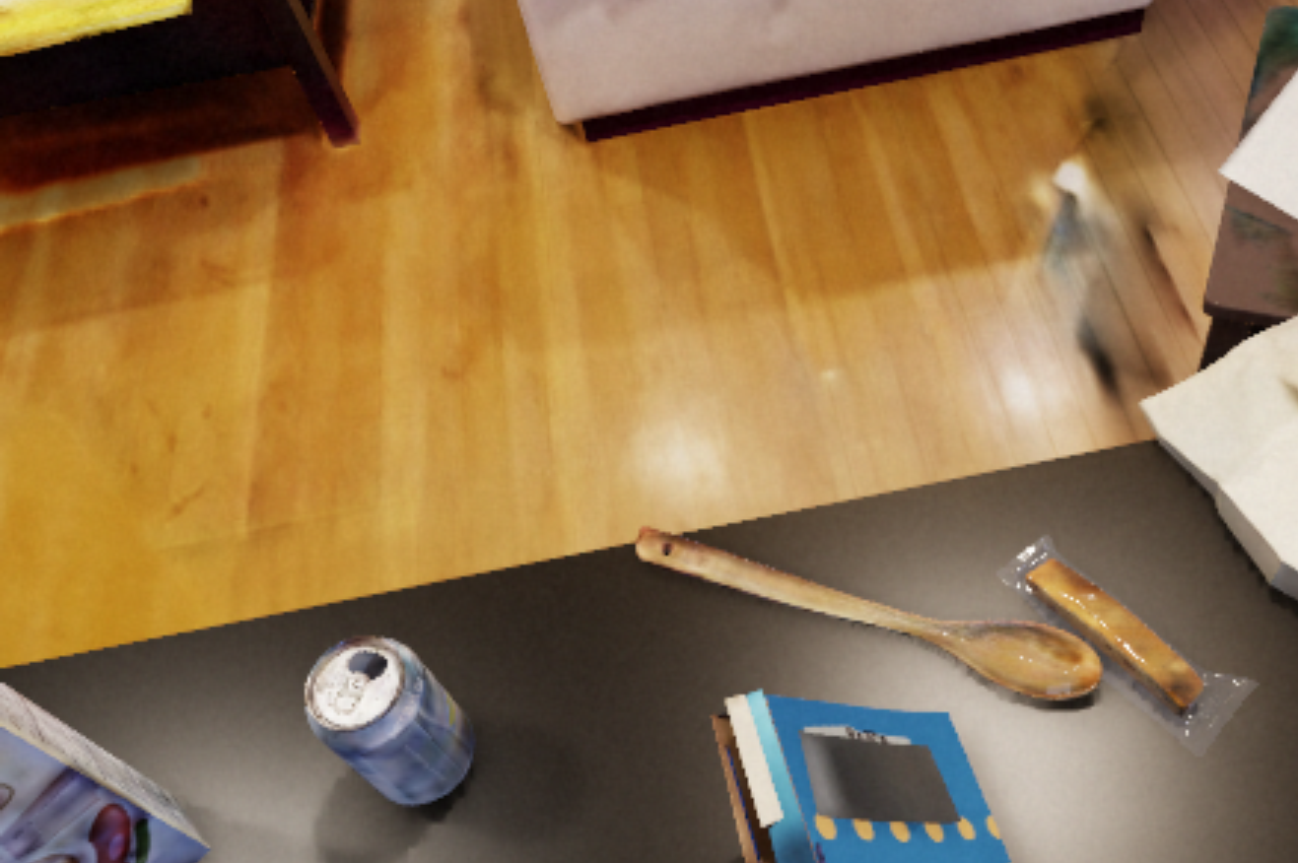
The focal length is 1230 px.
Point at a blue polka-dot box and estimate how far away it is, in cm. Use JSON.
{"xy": [823, 829], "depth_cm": 57.5}
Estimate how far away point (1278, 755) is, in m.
0.703
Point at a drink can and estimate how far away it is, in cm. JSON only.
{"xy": [403, 722], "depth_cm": 65.8}
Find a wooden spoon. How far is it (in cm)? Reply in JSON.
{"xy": [986, 651], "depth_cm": 75.1}
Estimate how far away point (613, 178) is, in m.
2.115
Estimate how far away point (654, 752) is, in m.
0.744
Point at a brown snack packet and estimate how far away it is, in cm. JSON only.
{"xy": [1160, 669], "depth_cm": 71.4}
